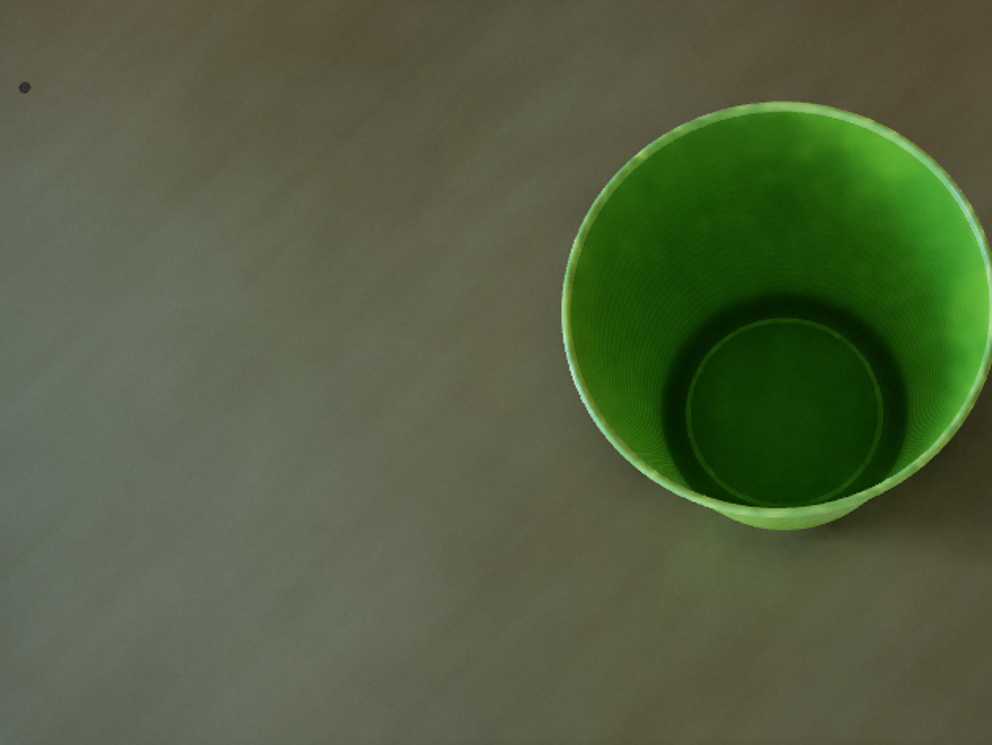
Depth to the green plastic cup, please. In cm, please. Answer in JSON. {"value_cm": 34.7}
Tell me if the green plastic cup would slide into a 6 centimeters opening without touching the sides. Answer in JSON. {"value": false}
